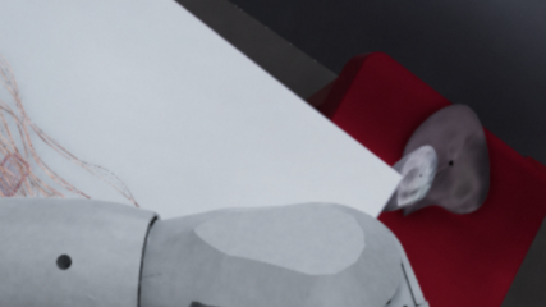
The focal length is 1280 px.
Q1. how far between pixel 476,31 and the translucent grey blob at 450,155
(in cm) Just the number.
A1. 17

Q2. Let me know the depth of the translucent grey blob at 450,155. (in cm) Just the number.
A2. 153

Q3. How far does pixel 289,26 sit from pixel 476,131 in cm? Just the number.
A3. 50

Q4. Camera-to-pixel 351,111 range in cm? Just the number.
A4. 155

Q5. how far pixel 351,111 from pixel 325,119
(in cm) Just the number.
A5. 32

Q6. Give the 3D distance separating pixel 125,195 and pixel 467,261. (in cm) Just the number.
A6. 53

